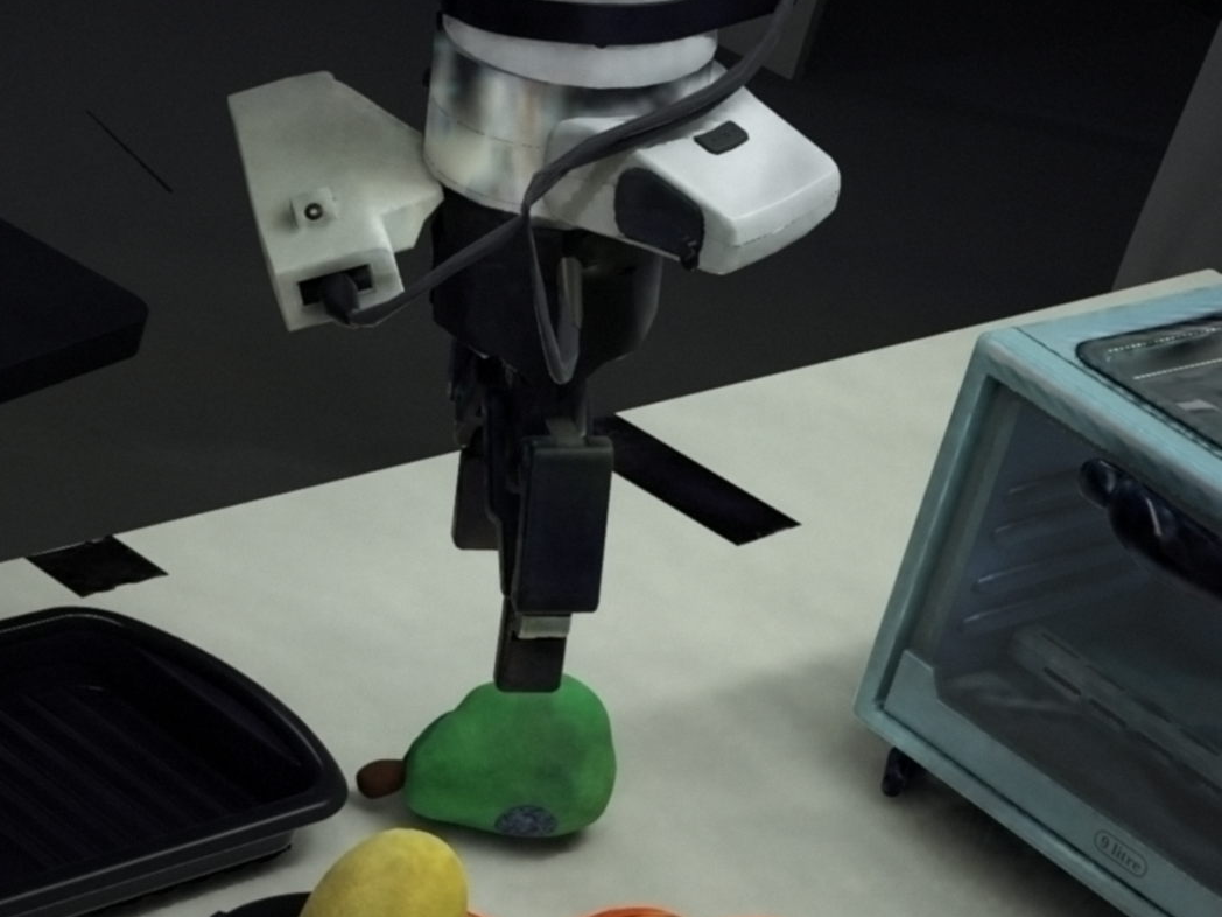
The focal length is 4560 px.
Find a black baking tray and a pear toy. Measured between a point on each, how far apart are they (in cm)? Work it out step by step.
Black baking tray: pixel (98, 789), depth ≈ 166.9 cm
Pear toy: pixel (496, 736), depth ≈ 169.6 cm
Difference across the image ≈ 14.7 cm
Depth difference = 169.6 - 166.9 = 2.7 cm
Straight-line distance = √(difference across the image² + depth difference²) = √(14.7² + 2.7²) = 14.9 cm
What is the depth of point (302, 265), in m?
1.380
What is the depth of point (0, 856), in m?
1.612
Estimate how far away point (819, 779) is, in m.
1.830
